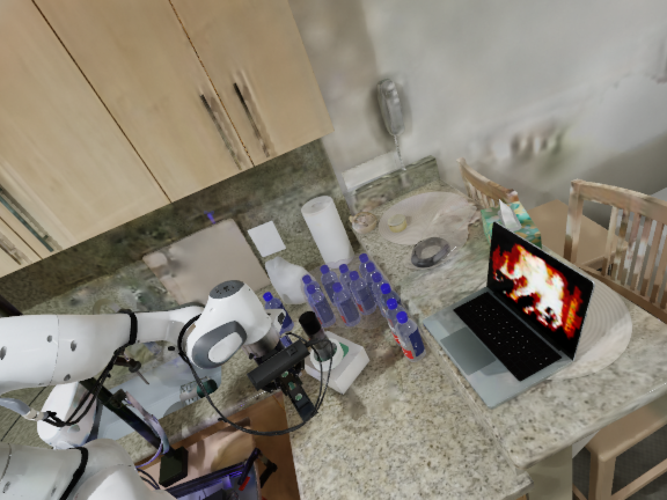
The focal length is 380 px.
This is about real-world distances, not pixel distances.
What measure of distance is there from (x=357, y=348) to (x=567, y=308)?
59.1 cm

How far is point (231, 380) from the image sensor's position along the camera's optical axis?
1341 millimetres

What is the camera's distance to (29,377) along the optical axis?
56.9 cm

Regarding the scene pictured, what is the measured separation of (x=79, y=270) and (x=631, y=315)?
180.9 centimetres

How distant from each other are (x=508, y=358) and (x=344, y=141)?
106.3 cm

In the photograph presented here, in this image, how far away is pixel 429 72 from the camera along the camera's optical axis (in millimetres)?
1530

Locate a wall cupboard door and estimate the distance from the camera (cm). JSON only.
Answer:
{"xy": [253, 37], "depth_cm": 104.2}

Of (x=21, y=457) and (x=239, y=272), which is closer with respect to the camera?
(x=21, y=457)

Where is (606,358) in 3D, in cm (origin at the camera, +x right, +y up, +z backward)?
(60.1, -23.8, -80.7)

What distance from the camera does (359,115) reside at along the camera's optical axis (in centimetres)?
154.5

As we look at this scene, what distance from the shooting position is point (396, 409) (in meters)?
1.027

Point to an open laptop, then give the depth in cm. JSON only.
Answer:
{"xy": [505, 321], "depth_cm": 96.4}

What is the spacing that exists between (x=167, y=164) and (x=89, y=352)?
0.681 metres

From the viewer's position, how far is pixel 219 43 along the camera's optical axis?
1.030 m

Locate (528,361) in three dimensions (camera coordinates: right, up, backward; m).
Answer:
(0.451, -0.258, -0.854)

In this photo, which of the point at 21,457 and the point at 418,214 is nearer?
the point at 21,457

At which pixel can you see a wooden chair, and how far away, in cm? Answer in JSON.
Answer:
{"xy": [664, 412], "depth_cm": 93.7}

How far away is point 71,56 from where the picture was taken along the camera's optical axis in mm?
978

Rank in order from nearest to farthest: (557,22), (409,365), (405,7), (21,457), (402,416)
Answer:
(21,457), (402,416), (409,365), (405,7), (557,22)

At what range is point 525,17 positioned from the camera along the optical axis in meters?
1.520
